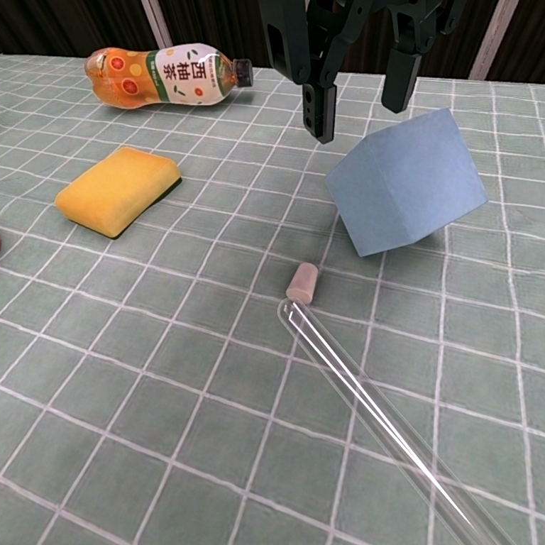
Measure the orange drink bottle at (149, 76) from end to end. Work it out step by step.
True size ~ 18.2 cm
Edges: (89, 79), (235, 72)
Size in pixels = sqrt((235 - 89)**2 + (79 - 72)**2) = 146 px
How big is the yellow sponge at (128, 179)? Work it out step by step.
True size ~ 9.8 cm
Edges: (78, 224), (157, 155)
Size in pixels = sqrt((157 - 78)**2 + (224 - 155)**2) = 105 px
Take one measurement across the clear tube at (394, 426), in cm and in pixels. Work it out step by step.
True size ~ 1.9 cm
Edges: (377, 442), (404, 418)
Size in pixels = sqrt((404 - 377)**2 + (442 - 418)**2) = 36 px
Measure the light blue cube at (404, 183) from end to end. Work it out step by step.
True size ~ 6.9 cm
Edges: (380, 129), (428, 234)
Size in pixels = sqrt((428 - 380)**2 + (234 - 129)**2) = 115 px
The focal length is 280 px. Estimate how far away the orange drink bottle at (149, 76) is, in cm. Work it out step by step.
Distance from the camera = focal length * true size / size in pixels = 280 * 18.2 / 146 = 34.9 cm
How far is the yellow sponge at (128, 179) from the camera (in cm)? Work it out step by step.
Distance from the camera = focal length * true size / size in pixels = 280 * 9.8 / 105 = 26.1 cm
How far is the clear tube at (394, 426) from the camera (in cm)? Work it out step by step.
Distance from the camera = focal length * true size / size in pixels = 280 * 1.9 / 36 = 14.8 cm
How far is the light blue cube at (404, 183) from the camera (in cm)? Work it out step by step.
Distance from the camera = focal length * true size / size in pixels = 280 * 6.9 / 115 = 16.8 cm
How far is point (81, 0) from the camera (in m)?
0.63
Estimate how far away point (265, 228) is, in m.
0.26
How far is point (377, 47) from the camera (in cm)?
60.2
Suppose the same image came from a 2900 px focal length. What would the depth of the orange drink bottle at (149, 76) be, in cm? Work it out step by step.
Distance from the camera = focal length * true size / size in pixels = 2900 * 18.2 / 146 = 361.5 cm
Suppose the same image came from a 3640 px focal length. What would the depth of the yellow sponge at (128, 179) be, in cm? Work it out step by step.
Distance from the camera = focal length * true size / size in pixels = 3640 * 9.8 / 105 = 339.7 cm
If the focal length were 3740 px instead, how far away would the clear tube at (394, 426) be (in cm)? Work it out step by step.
Distance from the camera = focal length * true size / size in pixels = 3740 * 1.9 / 36 = 197.4 cm
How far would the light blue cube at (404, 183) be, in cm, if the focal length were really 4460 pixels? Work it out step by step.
Distance from the camera = focal length * true size / size in pixels = 4460 * 6.9 / 115 = 267.6 cm
